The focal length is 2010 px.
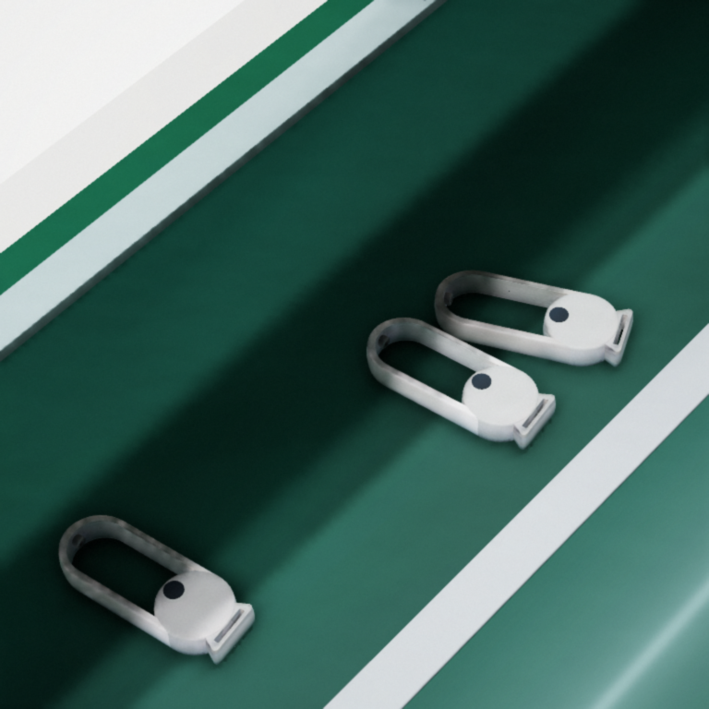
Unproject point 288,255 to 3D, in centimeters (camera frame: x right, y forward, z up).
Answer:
(-5.0, 152.3, 7.5)

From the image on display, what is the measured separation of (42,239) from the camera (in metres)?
1.534

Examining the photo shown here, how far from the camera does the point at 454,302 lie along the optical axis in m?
1.486

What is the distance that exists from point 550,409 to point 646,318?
0.120 metres

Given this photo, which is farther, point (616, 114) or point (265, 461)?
point (616, 114)

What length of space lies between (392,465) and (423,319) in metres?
0.133

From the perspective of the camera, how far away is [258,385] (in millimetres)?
1447

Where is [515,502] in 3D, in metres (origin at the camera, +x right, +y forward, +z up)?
(0.110, 1.372, -0.101)

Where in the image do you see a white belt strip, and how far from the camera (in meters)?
(606, 471), 1.372 meters

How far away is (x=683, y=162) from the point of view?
1.563 m

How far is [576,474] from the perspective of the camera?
1.372m

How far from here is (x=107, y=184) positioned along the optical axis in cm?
156.7

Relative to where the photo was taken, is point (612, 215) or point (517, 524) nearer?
point (517, 524)

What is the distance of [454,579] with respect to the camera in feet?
4.344

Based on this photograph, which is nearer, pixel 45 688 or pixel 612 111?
pixel 45 688

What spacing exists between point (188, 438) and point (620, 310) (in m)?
0.322

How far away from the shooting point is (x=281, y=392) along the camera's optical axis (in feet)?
4.729

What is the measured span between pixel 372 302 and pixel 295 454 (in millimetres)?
147
